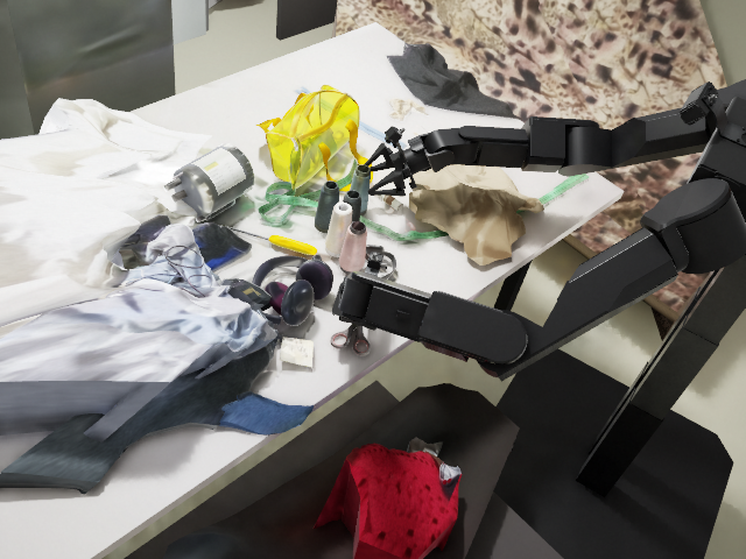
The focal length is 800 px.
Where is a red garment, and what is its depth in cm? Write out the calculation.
Position in the image: (392, 488)
Edge pixels: (335, 480), (450, 533)
Span in the image = √((450 - 335)² + (533 - 480)²) = 127 px
Real span ≈ 24.8 cm
Distance from the camera = focal length × real span / span in the image = 800 × 24.8 / 127 = 156.2 cm
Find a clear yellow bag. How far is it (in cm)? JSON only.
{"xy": [319, 112], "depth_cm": 195.5}
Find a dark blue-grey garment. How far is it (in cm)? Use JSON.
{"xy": [230, 409], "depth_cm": 139.2}
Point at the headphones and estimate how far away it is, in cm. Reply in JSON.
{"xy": [287, 305], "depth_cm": 150.0}
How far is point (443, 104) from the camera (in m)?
2.138
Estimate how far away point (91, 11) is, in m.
2.220
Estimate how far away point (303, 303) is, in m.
1.535
